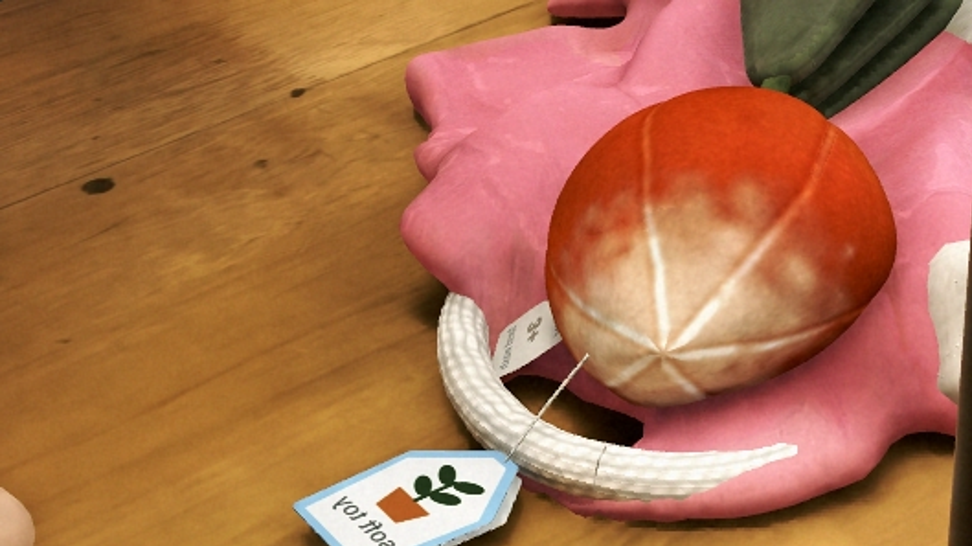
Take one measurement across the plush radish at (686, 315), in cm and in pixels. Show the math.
Real span ≈ 6.5 cm
Opposite edges: (562, 188), (755, 385)
Span in the image = √((755 - 562)² + (385 - 188)²) = 276 px
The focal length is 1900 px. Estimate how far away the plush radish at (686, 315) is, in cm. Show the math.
Depth = focal length · real span / span in the image = 1900 · 6.5 / 276 = 44.7 cm
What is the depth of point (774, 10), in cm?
51.4
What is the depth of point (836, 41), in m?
0.494
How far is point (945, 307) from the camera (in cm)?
43.3
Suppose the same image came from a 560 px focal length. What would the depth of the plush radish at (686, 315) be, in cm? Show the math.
Depth = focal length · real span / span in the image = 560 · 6.5 / 276 = 13.2 cm
